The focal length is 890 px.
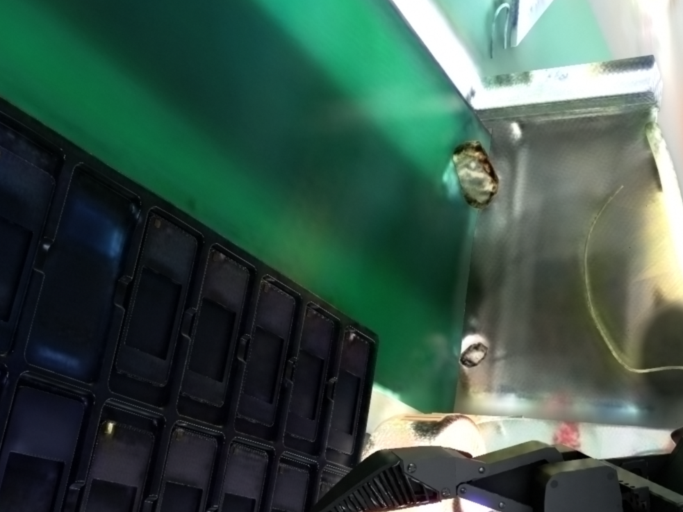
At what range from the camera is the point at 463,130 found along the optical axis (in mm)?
1158

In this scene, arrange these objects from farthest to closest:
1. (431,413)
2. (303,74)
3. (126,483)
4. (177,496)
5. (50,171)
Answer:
(431,413) → (303,74) → (177,496) → (126,483) → (50,171)

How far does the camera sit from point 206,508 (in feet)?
2.09

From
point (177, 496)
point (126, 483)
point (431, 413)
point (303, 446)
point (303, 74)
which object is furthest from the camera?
point (431, 413)

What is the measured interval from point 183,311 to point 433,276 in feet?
1.63

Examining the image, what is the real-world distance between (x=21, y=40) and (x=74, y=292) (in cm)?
15.9

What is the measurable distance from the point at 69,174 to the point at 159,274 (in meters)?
0.10

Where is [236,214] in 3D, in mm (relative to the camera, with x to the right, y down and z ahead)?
(-86, -34, 736)

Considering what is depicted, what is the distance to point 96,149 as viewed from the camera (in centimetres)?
60.5

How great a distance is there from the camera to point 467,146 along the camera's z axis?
112.2 centimetres

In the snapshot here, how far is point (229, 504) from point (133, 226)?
0.23m

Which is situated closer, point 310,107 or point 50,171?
point 50,171

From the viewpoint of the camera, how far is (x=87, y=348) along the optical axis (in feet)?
1.80

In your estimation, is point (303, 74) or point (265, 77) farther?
point (303, 74)

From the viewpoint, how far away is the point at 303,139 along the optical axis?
826 millimetres

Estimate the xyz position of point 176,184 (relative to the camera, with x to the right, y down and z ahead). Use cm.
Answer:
(-12.3, -5.4, 67.3)

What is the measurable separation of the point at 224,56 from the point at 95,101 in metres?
0.15

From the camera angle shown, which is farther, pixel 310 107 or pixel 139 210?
pixel 310 107

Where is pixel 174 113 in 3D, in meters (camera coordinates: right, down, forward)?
(-0.125, -0.107, 0.674)

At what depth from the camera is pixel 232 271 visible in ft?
2.20

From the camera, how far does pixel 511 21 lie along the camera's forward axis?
4.305 feet

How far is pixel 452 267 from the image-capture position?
1.12 metres

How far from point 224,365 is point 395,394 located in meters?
0.35
